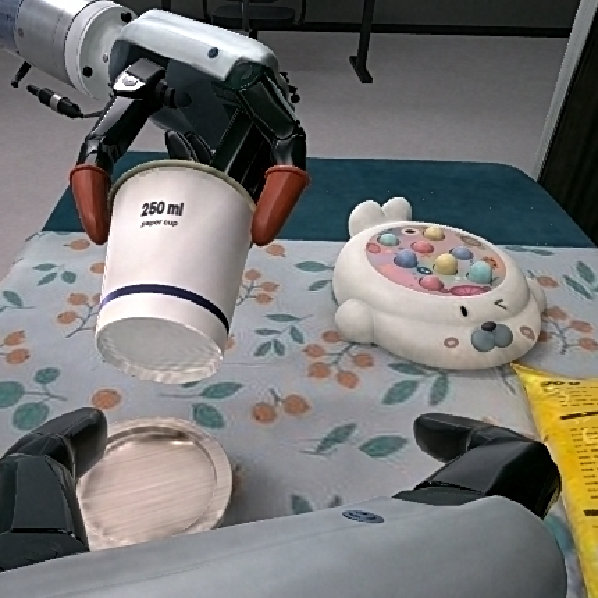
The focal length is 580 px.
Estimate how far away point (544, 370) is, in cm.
53.9
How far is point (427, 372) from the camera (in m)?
0.53
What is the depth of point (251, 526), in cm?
8.0
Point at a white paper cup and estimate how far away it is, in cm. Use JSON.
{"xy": [160, 252], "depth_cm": 22.9}
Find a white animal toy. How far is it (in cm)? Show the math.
Position in the image: (392, 263)
Endpoints: (338, 255), (540, 325)
Size in the image = sqrt((540 - 338)**2 + (325 - 255)**2) = 214 px
Physical size ~ 20.8 cm
Depth = focal length * physical size / size in the image = 580 * 20.8 / 214 = 56.4 cm
